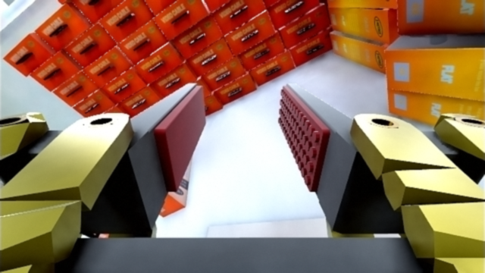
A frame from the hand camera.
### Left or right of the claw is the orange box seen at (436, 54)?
Right.

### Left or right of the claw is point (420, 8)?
Right.

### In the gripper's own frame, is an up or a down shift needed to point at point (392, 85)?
Down.

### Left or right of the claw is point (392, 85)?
Right.

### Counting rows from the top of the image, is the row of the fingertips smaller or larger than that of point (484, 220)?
Smaller.

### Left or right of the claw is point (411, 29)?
Right.

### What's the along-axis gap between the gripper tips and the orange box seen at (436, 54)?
7.1 centimetres.

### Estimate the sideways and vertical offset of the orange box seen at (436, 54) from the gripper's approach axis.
Right: 16.0 centimetres, up: 2.1 centimetres.

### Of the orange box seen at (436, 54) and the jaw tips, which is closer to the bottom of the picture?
The jaw tips.

